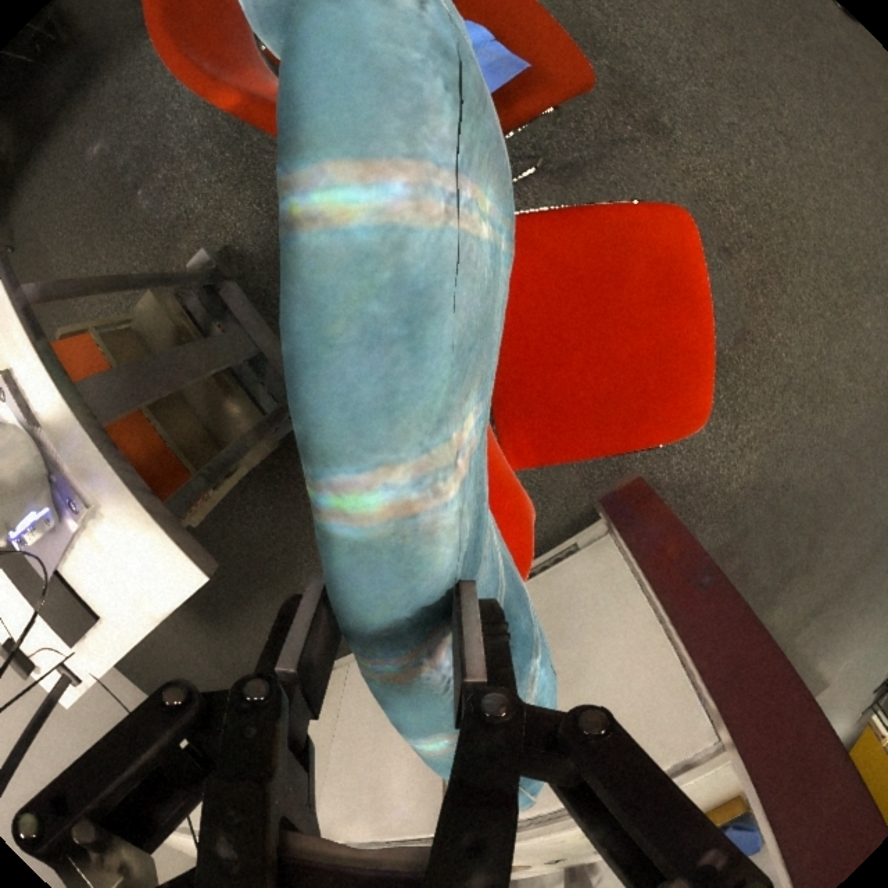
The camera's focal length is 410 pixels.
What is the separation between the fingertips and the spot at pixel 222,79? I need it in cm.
44.9 centimetres.
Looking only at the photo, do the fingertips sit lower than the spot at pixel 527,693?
No.
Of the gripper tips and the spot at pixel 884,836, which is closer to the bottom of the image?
The spot at pixel 884,836.
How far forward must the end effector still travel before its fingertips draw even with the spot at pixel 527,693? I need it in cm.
4.0 centimetres.
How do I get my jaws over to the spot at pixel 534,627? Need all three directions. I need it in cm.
7.2 centimetres right; 11.0 centimetres down; 9.0 centimetres forward.
